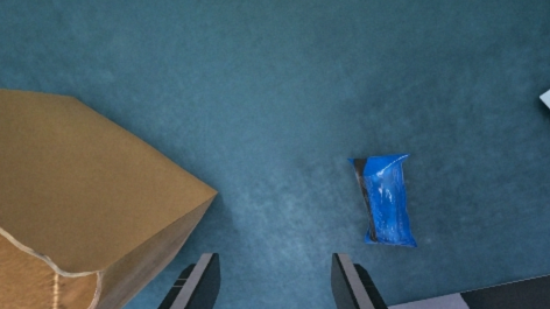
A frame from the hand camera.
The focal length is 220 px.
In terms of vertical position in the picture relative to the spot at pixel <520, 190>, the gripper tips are further down.
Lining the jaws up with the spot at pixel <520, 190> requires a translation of 243 millimetres to the right and 3 millimetres up.
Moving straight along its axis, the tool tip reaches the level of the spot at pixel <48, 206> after 46 millimetres.
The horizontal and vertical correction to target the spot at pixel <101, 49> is 215 millimetres to the left and 155 millimetres up.
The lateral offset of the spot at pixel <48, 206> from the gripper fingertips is 159 millimetres to the left.
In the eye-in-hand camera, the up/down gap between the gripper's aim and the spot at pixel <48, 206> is 16 millimetres up.
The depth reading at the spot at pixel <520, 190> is 226 millimetres.
